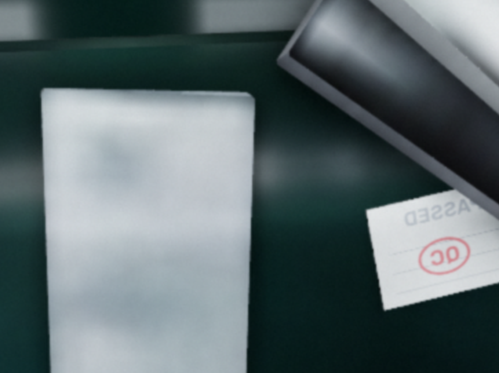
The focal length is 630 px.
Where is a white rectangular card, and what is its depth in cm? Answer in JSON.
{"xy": [414, 256], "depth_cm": 19.6}
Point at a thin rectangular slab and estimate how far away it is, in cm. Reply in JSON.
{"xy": [137, 180], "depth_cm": 18.1}
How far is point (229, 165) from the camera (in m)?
0.182
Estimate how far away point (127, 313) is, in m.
0.189
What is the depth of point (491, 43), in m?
0.154
